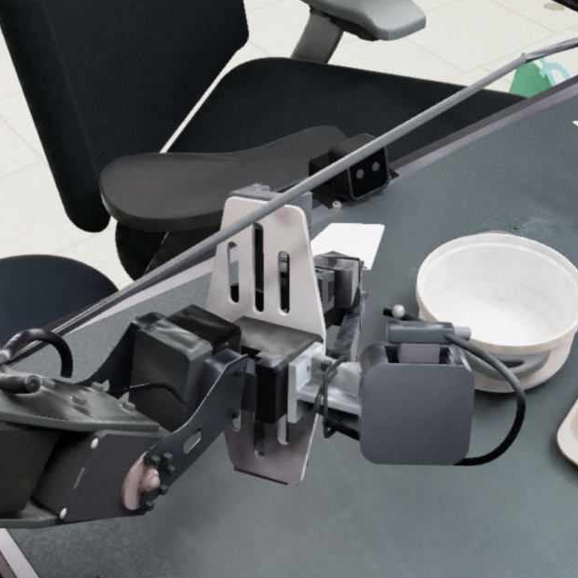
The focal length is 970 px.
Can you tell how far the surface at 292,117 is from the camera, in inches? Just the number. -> 53.4
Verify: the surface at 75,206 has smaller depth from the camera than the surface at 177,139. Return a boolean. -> true
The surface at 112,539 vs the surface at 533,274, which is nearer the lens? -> surface at 112,539
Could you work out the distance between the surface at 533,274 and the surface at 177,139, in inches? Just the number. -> 28.0
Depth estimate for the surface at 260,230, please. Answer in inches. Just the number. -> 18.5
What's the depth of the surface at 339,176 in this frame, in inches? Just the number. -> 33.1
